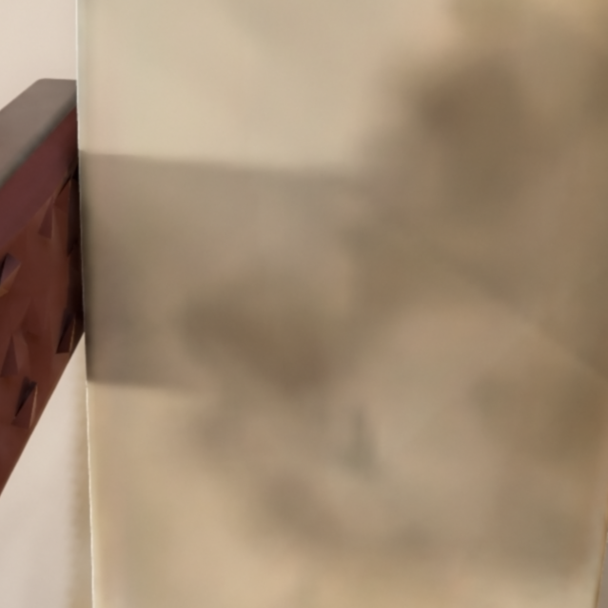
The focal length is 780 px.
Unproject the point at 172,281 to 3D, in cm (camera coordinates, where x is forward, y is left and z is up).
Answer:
(6.1, 1.0, 0.2)

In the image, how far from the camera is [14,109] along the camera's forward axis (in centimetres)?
6.5

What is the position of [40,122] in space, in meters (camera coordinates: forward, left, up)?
(0.063, 0.021, 0.015)

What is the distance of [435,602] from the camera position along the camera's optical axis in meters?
0.068

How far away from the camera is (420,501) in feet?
0.214

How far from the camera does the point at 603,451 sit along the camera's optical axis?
62mm

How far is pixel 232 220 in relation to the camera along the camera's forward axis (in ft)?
0.195

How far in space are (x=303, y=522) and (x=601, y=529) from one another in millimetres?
24

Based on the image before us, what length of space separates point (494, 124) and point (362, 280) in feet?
0.050

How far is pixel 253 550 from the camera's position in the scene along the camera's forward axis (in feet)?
0.223

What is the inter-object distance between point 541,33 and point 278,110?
0.065 ft

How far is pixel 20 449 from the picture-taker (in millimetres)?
56

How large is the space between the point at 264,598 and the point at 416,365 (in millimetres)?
25

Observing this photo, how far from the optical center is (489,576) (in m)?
0.066

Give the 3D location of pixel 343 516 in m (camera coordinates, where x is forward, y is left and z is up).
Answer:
(0.066, -0.003, -0.017)

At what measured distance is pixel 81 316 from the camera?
2.63 inches

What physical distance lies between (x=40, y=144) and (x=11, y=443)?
23 mm
